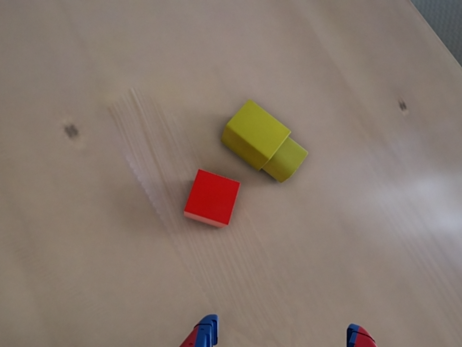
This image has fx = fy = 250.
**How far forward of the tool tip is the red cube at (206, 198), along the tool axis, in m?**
0.045 m ahead.

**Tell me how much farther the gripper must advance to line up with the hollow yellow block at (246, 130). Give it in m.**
Around 0.068 m to go.

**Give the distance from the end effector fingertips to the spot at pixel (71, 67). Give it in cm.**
22.7 cm, roughly.

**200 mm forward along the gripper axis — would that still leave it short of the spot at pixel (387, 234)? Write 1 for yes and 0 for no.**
0

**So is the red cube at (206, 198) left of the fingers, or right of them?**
Left, judging by the image.

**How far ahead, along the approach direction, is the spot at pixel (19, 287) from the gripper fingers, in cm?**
The spot at pixel (19, 287): 3.5 cm.

